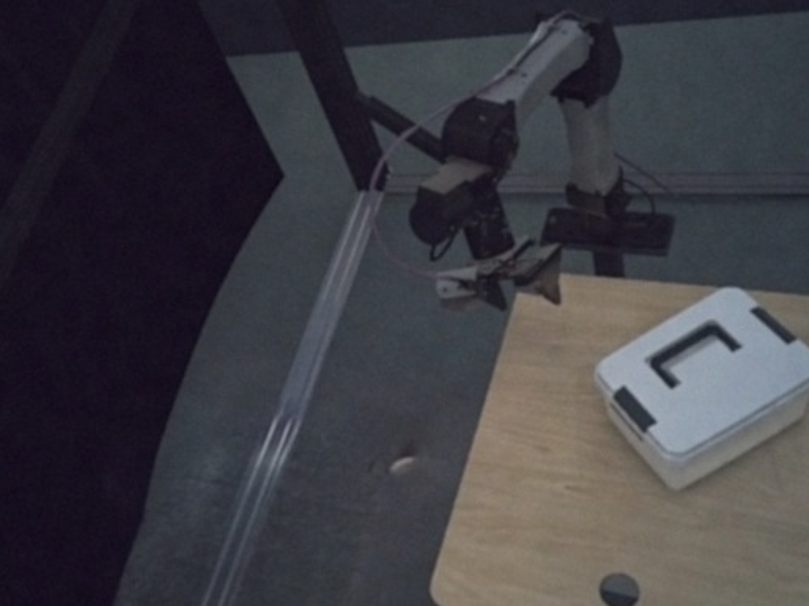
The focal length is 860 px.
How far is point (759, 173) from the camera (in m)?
2.133
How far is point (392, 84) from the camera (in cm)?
283.3
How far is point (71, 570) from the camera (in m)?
1.980
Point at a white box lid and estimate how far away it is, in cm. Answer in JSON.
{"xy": [683, 384], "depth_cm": 113.6}
